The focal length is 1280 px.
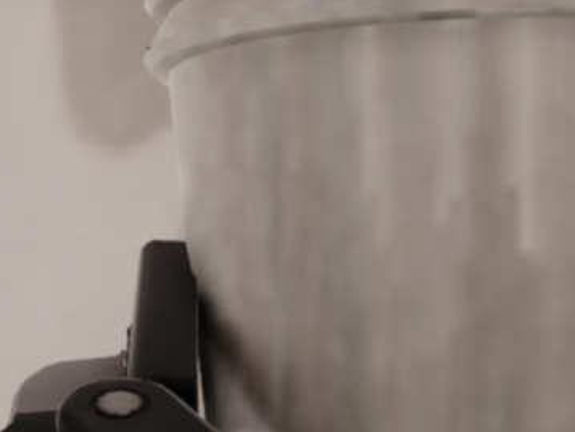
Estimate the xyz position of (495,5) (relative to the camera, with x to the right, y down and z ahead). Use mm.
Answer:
(19, -19, 119)

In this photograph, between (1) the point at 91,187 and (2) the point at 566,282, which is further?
(1) the point at 91,187

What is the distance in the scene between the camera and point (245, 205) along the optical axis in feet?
0.444

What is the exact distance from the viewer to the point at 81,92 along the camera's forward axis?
247 millimetres

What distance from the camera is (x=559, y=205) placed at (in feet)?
0.402

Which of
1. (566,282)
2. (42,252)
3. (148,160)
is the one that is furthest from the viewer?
(148,160)

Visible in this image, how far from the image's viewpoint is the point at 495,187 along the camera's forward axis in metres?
0.123

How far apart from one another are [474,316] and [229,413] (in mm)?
33

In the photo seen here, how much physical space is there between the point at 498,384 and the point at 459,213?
17 millimetres

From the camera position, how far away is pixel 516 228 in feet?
0.402

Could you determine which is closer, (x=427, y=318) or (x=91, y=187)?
(x=427, y=318)

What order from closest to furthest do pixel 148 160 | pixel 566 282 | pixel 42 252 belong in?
pixel 566 282, pixel 42 252, pixel 148 160

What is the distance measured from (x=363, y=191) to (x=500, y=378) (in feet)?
0.073

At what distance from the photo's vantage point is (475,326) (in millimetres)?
124

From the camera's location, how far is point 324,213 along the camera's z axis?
0.128 m

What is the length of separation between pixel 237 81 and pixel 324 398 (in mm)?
34

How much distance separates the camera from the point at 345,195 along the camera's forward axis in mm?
127

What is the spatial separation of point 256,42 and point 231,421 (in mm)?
42

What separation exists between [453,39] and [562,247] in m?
0.022

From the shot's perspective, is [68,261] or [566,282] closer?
[566,282]

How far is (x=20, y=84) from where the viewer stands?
0.231 metres

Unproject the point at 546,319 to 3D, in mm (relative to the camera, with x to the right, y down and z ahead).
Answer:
(25, 10, 123)

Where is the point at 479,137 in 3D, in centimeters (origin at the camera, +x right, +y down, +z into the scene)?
(1.8, -0.7, 12.2)
